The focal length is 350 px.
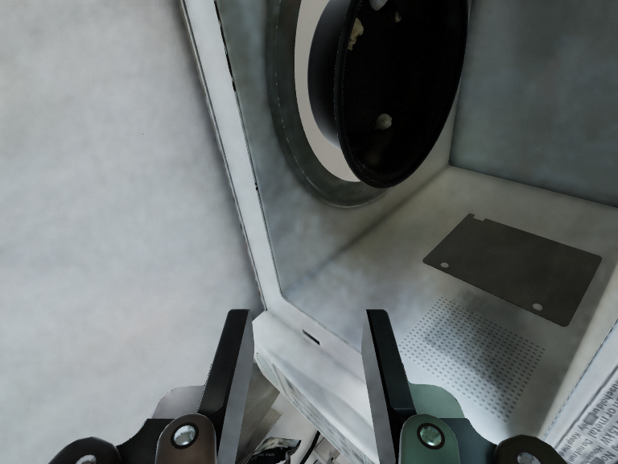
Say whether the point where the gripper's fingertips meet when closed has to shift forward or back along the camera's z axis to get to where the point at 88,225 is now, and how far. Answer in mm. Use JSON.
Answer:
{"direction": "forward", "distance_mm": 123}

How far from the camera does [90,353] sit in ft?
0.92

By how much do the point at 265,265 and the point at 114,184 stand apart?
0.14 metres

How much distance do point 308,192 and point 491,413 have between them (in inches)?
8.55

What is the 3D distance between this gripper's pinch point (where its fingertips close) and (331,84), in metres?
0.18

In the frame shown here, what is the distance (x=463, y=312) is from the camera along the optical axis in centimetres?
30.7

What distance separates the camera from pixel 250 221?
0.31 metres

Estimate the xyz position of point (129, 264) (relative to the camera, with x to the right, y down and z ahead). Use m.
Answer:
(-0.142, 0.026, 0.277)

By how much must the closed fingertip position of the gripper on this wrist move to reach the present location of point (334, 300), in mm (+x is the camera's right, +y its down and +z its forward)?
(25, 33, 211)

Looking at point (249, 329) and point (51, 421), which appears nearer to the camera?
point (249, 329)

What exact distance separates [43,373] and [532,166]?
21.53 inches

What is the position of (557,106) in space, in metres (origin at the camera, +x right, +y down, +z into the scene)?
(0.280, -0.141, 0.394)

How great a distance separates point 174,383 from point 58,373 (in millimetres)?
115

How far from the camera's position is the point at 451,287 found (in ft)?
1.09

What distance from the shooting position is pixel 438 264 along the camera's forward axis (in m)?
0.36

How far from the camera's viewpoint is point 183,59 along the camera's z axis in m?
0.25

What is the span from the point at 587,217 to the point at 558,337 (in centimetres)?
18.9

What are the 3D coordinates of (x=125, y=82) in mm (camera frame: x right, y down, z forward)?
(-120, -98, 229)

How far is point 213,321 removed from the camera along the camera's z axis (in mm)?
365

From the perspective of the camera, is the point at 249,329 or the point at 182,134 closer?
the point at 249,329

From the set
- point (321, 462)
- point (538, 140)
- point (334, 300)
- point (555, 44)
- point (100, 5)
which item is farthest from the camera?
point (321, 462)

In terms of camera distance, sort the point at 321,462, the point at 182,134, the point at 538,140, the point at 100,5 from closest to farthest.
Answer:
the point at 100,5 → the point at 182,134 → the point at 538,140 → the point at 321,462

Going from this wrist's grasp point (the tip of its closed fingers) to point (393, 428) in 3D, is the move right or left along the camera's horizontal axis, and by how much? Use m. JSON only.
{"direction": "right", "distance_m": 0.020}

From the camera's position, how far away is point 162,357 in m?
0.33

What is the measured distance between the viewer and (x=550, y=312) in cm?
29.6

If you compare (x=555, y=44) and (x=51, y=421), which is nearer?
(x=51, y=421)

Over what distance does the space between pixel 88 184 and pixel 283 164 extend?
13.8 cm
